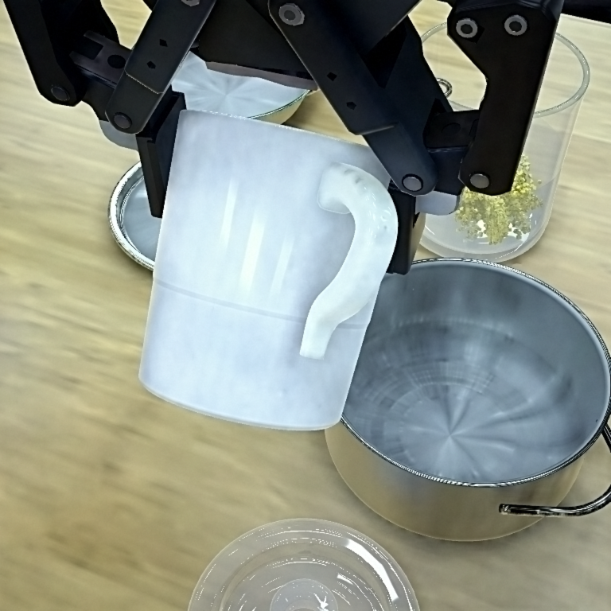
Q1. I want to know how far the white mug at (306,211) is from the spot at (270,283).
A1. 0.022m

Q2. I want to know how far the spot at (433,303) is from the spot at (520,395).
[A] 0.060m
[B] 0.030m
A2. A

Q3. I want to know how far the spot at (134,256) is from the spot at (379,505).
[A] 0.278m
[B] 0.567m
[C] 0.195m
[D] 0.397m
A3. C

Q4. I want to know how far the spot at (90,274) is from the spot at (301,443).
[A] 0.154m
[B] 0.100m
[C] 0.236m
[D] 0.065m
A4. A

Q5. How much more distant from the viewpoint is the spot at (520,395) than the white mug at (306,211)?
[A] 0.094m
[B] 0.192m
[C] 0.046m
[D] 0.391m
A5. B

Q6. Estimate the distance between the camera and the spot at (90,274).
[A] 0.504m
[B] 0.766m
[C] 0.218m
[D] 0.331m
A6. A

Q7. How far away from the viewer does the spot at (134,256) sit?
[A] 0.501m
[B] 0.255m
[C] 0.987m
[D] 0.129m
A7. A

Q8. What's the distance to the spot at (270,283) from the camera position?
[A] 0.136m
[B] 0.071m
[C] 0.498m
[D] 0.260m
A8. D

